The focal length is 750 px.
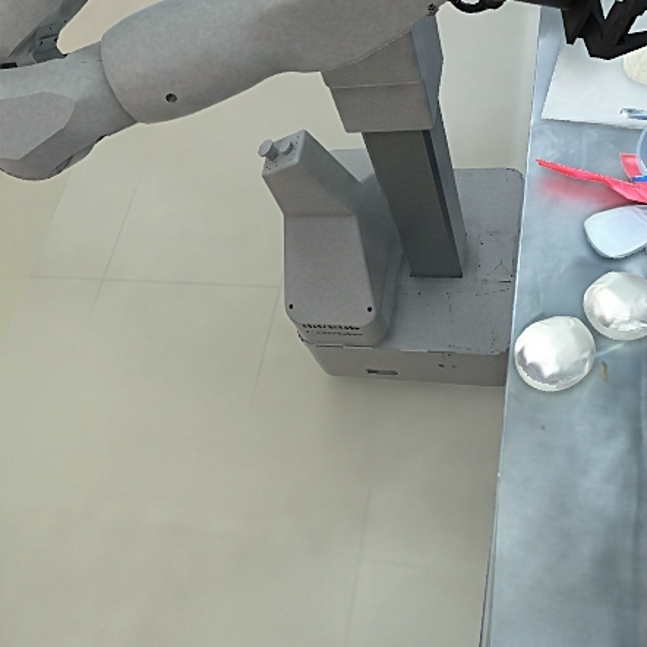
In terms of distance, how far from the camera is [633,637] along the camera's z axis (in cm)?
80.1

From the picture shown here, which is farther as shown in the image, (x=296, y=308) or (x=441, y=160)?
(x=296, y=308)

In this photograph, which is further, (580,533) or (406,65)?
(406,65)

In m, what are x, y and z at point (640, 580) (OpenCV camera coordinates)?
(0.341, 0.275, 0.822)

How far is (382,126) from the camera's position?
1.25 metres

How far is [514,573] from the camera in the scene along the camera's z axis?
85.9cm

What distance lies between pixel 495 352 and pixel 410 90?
665 millimetres

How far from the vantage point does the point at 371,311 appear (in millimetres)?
1625

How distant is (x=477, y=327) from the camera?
165.5 cm

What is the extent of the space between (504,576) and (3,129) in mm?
711

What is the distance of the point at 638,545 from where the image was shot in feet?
2.75

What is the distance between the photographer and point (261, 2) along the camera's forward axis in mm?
632

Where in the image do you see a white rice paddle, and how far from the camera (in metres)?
(625,220), 1.007 metres

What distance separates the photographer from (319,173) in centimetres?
150.9

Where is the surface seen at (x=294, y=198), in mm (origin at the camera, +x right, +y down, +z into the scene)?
(-60, -264, 1570)

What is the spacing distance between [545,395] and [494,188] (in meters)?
0.97

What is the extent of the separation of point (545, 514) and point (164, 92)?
0.62 m

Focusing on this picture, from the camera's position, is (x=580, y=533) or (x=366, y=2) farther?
(x=580, y=533)

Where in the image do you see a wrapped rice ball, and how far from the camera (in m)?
[552, 353], 0.908 m
